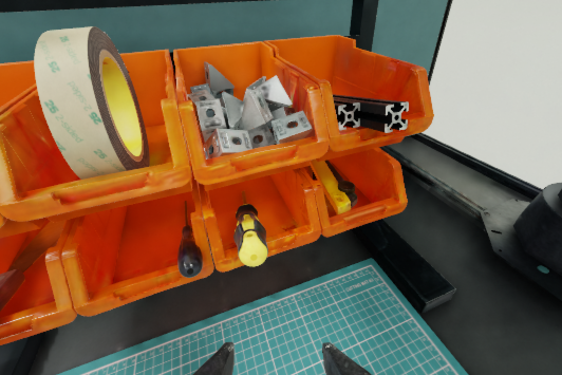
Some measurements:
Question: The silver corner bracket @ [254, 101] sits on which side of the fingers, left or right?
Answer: left

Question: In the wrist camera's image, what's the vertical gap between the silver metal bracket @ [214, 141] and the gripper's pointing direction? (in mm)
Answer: up by 88

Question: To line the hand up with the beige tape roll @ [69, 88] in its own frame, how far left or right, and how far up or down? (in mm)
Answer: left by 114 and up by 121

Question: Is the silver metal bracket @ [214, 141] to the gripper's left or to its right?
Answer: left

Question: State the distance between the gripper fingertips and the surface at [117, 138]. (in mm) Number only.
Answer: 153

